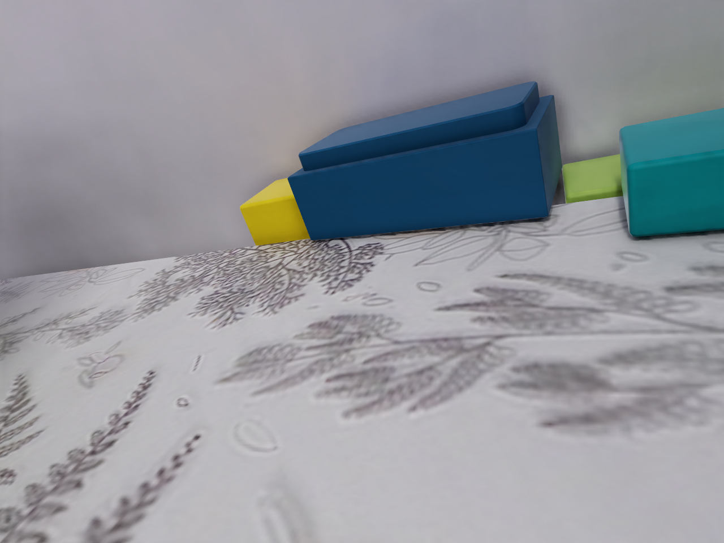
does the blue toy block at pixel (498,156) sit further than 20 cm away from the lens
Answer:
Nope
What's the front-to-back distance from point (642,503) to point (205,69), relative to the camera? Answer in a sentence.
Answer:
Along the optical axis, point (205,69) lies beyond point (642,503) by 10.7 cm.
Report the depth value at point (264,367). Answer in a sentence.
Answer:
The camera sees point (264,367) at a depth of 8.0 cm.
Quick one: depth of point (501,73)? Answer in a sentence.
Answer:
The estimated depth of point (501,73) from the camera is 12.0 cm.
Is point (4,110) nearer the camera than point (16,523), or is it the reverse? Answer in a sentence.
Answer:
Between point (4,110) and point (16,523), the one closer to the camera is point (16,523).
If I'm looking through this camera, how far away is point (378,294)? Answer in a sentence.
Answer:
The estimated depth of point (378,294) from the camera is 9.1 cm.
